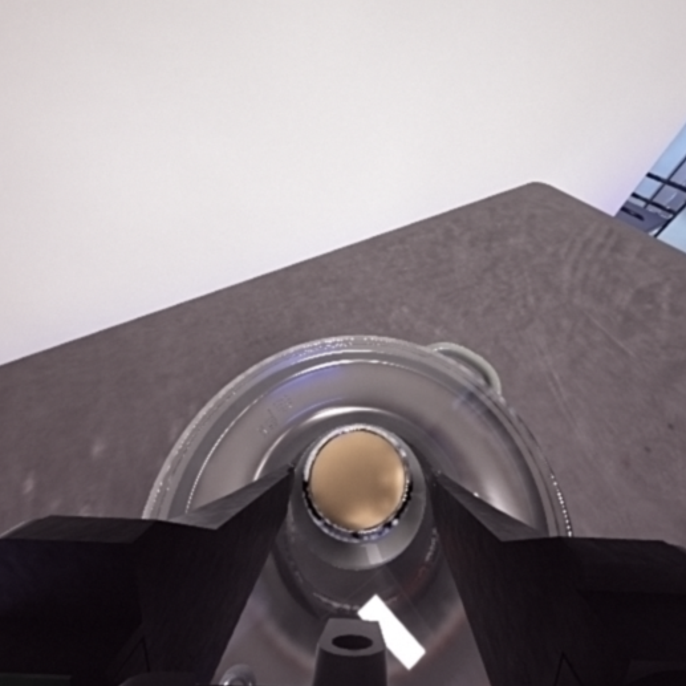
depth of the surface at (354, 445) 11.1 centimeters
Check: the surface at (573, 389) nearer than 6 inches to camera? no
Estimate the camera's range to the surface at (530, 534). 6.4 centimeters
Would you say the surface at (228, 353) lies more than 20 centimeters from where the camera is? yes
